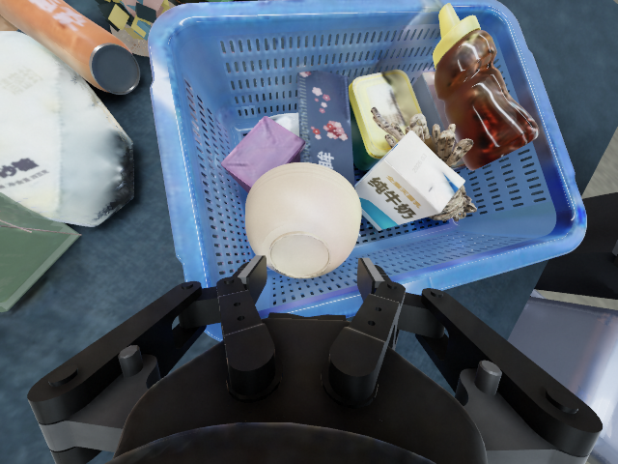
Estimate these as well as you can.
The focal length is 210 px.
the purple box @ [264, 144] horizontal offset from tool tip:
4.8 cm to the left
end effector to the spot at [319, 134] axial:
9.4 cm
the orange can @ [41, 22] distance from lens:
19.8 cm
fingertip move to the beige bowl @ [305, 197] (L/R, U/D, F/B):
0.5 cm to the left, then 5.0 cm up, then 1.7 cm forward
the honey bottle @ [471, 74] horizontal offset from tool tip:
14.1 cm to the right
the orange can lateral side relative to the gripper:
left
